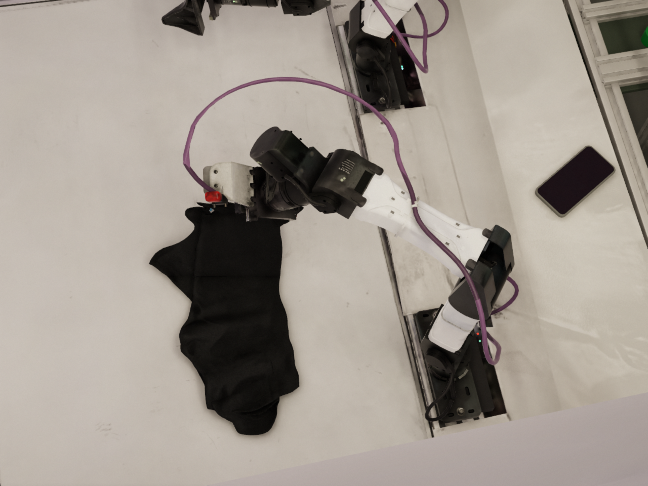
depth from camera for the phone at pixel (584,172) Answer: The estimated depth of the phone at pixel (584,172) from the camera is 7.2 ft.
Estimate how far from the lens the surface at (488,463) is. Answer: The distance from the camera to the surface at (488,463) comes out to 4.3 ft.
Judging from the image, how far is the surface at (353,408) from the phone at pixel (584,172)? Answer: Measured point to point, the surface at (353,408) and the phone at pixel (584,172) are 2.1 ft apart.
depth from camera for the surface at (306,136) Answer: The surface at (306,136) appears at a camera distance of 7.2 ft.
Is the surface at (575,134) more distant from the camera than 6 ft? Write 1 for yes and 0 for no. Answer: 1
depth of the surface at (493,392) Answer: The distance from the camera to the surface at (493,392) is 6.8 ft.
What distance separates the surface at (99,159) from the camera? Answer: The distance from the camera to the surface at (99,159) comes out to 7.1 ft.
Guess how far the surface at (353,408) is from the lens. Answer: The z-distance from the camera to the surface at (353,408) is 6.6 ft.
